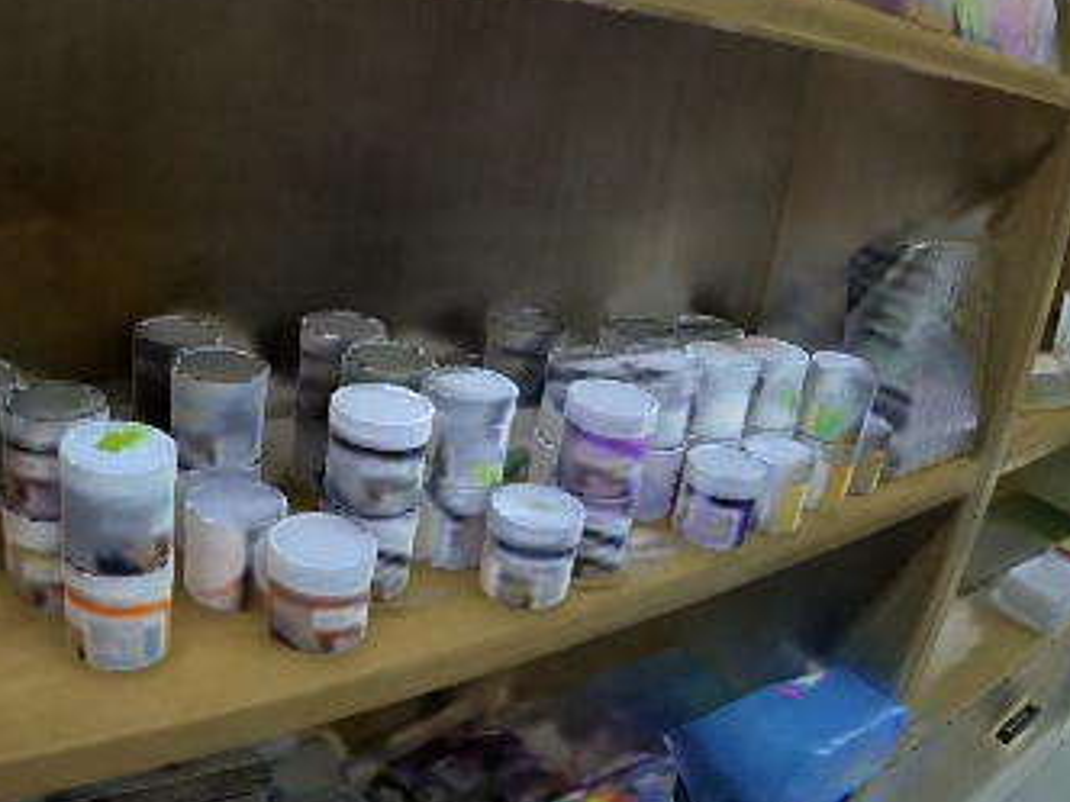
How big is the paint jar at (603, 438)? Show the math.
Real span: about 7.1 cm
Opposite edges: (589, 495), (618, 380)
Apparent span = sqrt((618 - 589)^2 + (495 - 380)^2) = 119 px
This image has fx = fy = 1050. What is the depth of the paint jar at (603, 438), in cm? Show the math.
Distance = focal length * real span / apparent span = 1050 * 7.1 / 119 = 62.6 cm
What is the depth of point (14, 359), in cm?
62.8
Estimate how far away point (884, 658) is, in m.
0.94
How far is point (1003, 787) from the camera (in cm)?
147.5
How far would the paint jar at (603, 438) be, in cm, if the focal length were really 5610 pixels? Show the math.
Distance = focal length * real span / apparent span = 5610 * 7.1 / 119 = 334.7 cm
